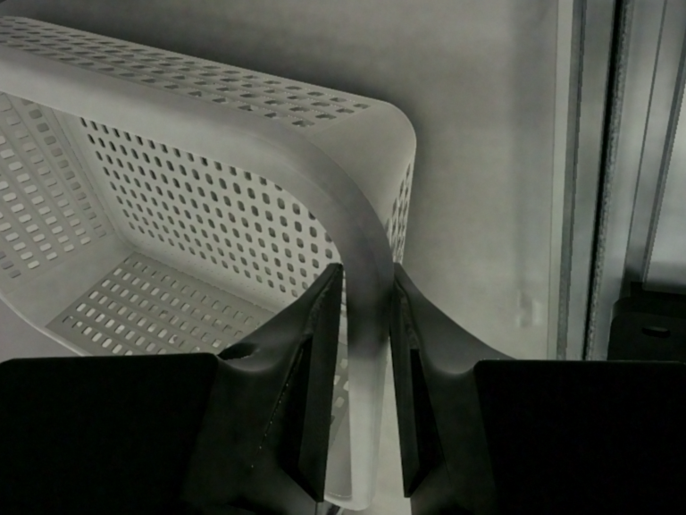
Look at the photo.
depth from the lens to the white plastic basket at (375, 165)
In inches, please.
Around 5.6 inches
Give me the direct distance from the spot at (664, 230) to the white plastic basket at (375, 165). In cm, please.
Around 13.1 centimeters
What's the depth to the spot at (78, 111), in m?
Around 0.126 meters
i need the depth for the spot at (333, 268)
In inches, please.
Around 5.5 inches
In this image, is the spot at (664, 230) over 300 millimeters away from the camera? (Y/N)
N
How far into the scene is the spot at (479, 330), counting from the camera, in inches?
Around 10.3 inches
